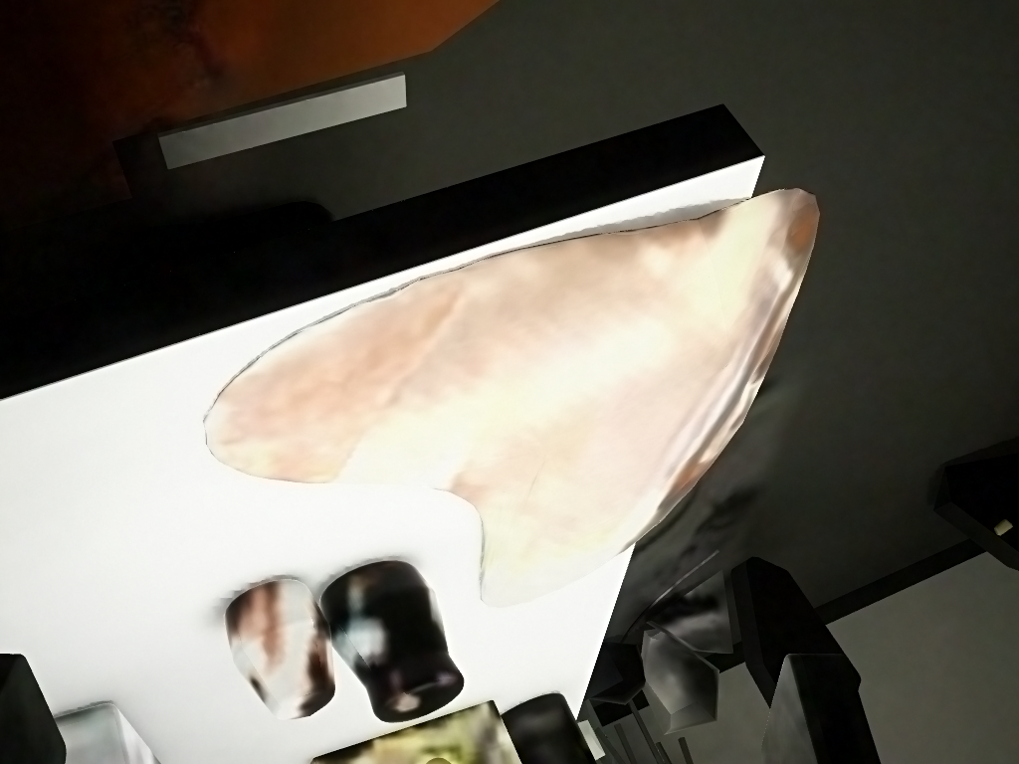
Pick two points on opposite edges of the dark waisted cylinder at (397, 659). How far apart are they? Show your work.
Actual span ≈ 7.6 cm
Edges: (366, 564), (416, 718)
Apparent span = √((416 − 366)² + (718 − 564)²) = 162 px
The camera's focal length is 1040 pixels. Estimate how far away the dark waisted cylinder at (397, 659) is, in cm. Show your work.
Depth = focal length × actual span ÷ apparent span = 1040 × 7.6 ÷ 162 = 48.8 cm
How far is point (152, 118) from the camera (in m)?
1.034
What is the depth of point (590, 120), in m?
1.329
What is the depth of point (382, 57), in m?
1.093
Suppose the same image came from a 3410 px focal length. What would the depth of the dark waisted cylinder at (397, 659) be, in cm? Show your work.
Depth = focal length × actual span ÷ apparent span = 3410 × 7.6 ÷ 162 = 160.0 cm
